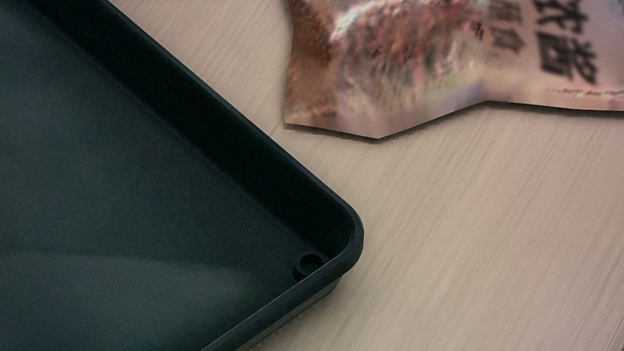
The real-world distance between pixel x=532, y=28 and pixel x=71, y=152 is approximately two hundred millimetres.
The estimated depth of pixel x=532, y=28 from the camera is nine hundred seventy-six millimetres.
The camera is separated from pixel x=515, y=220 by nine hundred twenty-eight millimetres.
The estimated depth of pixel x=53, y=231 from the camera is nine hundred ten millimetres.
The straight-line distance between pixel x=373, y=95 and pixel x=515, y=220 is eighty millimetres.
